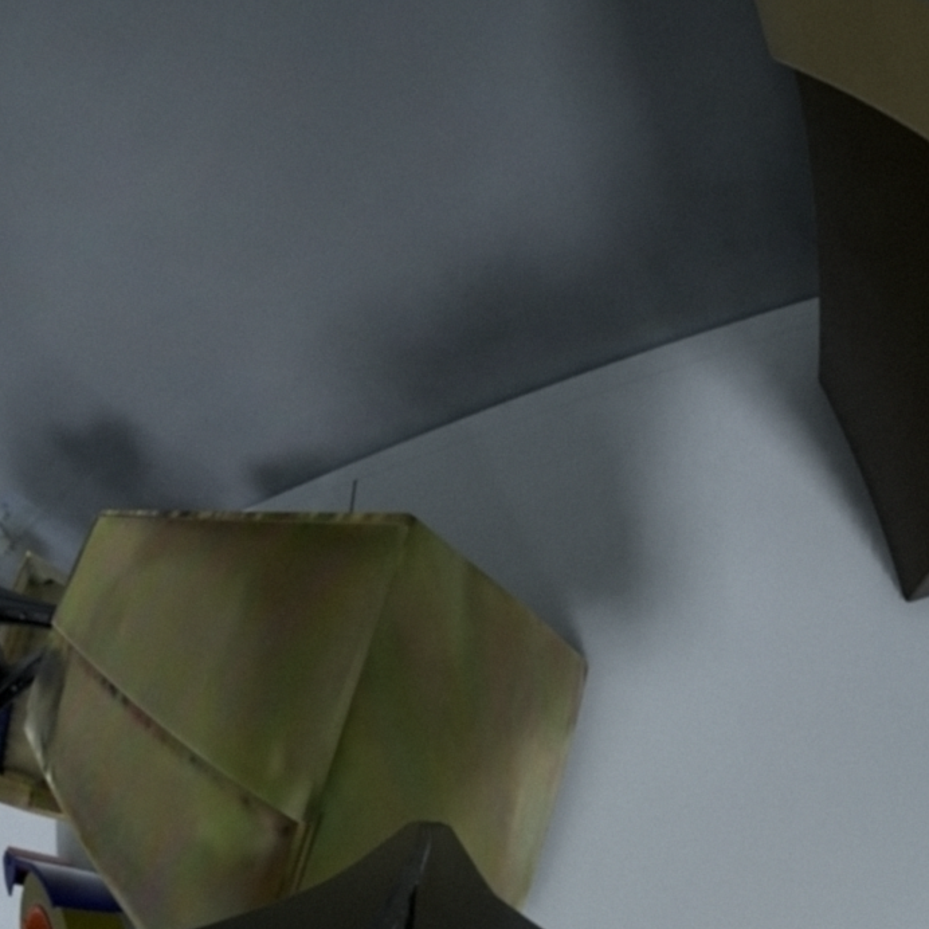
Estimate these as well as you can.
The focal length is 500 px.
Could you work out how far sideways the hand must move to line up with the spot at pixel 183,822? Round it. Left 5 cm
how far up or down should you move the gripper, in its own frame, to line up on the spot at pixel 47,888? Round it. Down 17 cm
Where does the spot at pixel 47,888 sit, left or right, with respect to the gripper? Left
